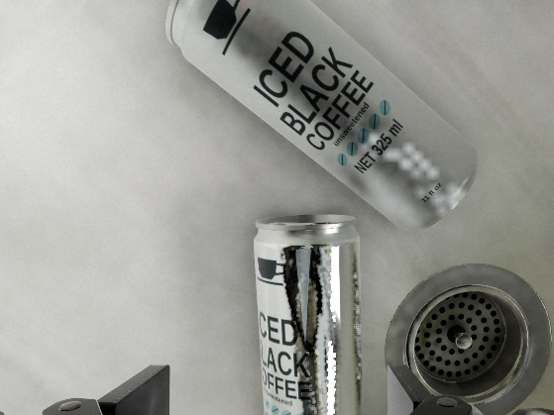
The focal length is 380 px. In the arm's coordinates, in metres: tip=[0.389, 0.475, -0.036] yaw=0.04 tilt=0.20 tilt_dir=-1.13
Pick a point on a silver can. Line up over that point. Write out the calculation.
Silver can: at (319, 354)
Where the gripper would land: (283, 338)
Offset right in the image ≈ 0.018 m
Offset up in the image ≈ -0.007 m
Image right, in the arm's axes = (cos(yaw), sin(yaw)) = (cos(0.04), sin(0.04)) = (0.999, 0.040)
Image up, in the arm's axes = (-sin(yaw), cos(yaw)) = (-0.040, 0.999)
Move = offset right · image right + offset up · image up = 0.018 · (0.999, 0.040) + (-0.007) · (-0.040, 0.999) = (0.018, -0.006) m
Target = tip + move = (0.389, 0.475) + (0.018, -0.006) = (0.407, 0.469) m
Distance to move = √(0.018² + (-0.006)²) = 0.019 m
Already lined up (within 0.02 m)? 0.019 < 0.02, so yes
